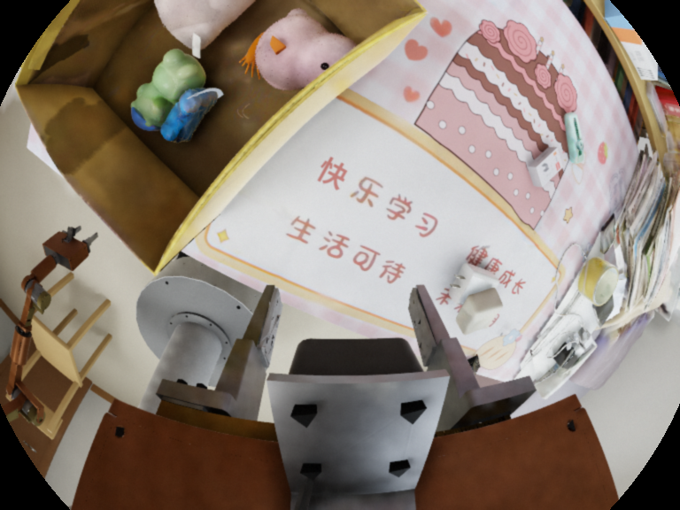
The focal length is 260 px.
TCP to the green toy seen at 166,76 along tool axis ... 9.1 cm
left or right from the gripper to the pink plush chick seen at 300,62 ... left
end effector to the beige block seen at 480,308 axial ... 7.8 cm
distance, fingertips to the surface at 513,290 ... 30.9 cm
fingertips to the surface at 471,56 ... 26.3 cm
